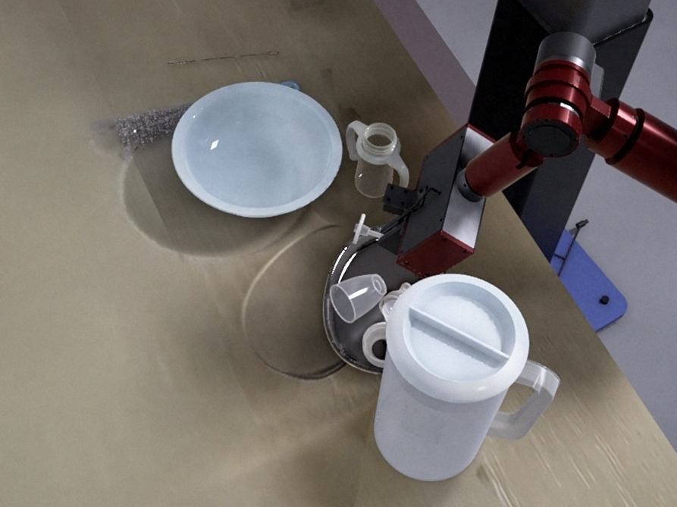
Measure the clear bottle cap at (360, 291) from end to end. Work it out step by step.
Real span ≈ 6.6 cm
Edges: (334, 309), (381, 278)
Apparent span = √((381 - 334)² + (309 - 278)²) = 56 px
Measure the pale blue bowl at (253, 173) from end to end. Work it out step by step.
Real span ≈ 20.4 cm
Edges: (171, 149), (341, 149)
Apparent span = 341 - 171 = 170 px
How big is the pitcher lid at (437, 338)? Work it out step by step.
Real span ≈ 13.4 cm
Edges: (386, 338), (528, 338)
Apparent span = 528 - 386 = 142 px
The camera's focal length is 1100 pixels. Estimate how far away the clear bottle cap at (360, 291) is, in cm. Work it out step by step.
Distance from the camera = focal length · real span / apparent span = 1100 · 6.6 / 56 = 129.6 cm
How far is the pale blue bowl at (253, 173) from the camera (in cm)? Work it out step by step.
Distance from the camera = focal length · real span / apparent span = 1100 · 20.4 / 170 = 132.0 cm
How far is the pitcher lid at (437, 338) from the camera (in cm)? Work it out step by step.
Distance from the camera = focal length · real span / apparent span = 1100 · 13.4 / 142 = 103.8 cm
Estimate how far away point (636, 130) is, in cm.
107.1
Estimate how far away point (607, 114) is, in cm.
106.7
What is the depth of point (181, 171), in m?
1.295
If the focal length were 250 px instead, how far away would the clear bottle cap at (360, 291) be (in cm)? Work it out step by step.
Distance from the camera = focal length · real span / apparent span = 250 · 6.6 / 56 = 29.5 cm
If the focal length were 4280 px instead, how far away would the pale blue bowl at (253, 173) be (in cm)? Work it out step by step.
Distance from the camera = focal length · real span / apparent span = 4280 · 20.4 / 170 = 513.6 cm
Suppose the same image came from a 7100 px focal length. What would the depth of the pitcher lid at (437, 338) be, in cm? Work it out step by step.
Distance from the camera = focal length · real span / apparent span = 7100 · 13.4 / 142 = 670.0 cm
